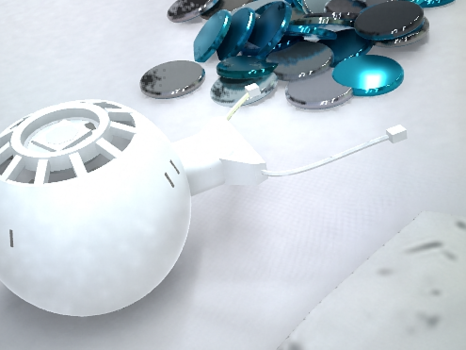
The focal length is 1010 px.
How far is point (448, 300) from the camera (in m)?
0.28
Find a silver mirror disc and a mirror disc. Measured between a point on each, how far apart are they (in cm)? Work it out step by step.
Silver mirror disc: at (402, 40), depth ≈ 40.0 cm
Mirror disc: at (386, 71), depth ≈ 38.7 cm
Offset in the image plane ≈ 1.6 cm
Depth offset = 40.0 - 38.7 = 1.3 cm
Total distance = sqrt(offset in the image plane^2 + depth offset^2) = sqrt(1.6^2 + 1.3^2) = 2.1 cm
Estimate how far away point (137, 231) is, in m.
0.28
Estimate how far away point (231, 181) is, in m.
0.30
